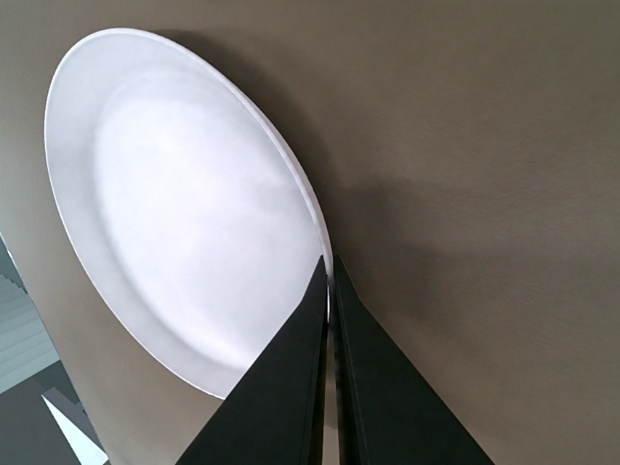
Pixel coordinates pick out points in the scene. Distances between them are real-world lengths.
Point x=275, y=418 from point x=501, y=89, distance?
4 inches.
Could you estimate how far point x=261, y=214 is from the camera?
4 inches.
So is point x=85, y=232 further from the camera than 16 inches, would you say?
No.
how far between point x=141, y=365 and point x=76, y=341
5 inches.
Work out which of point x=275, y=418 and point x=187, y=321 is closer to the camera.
Point x=275, y=418.
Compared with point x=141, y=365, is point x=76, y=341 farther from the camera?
Yes.
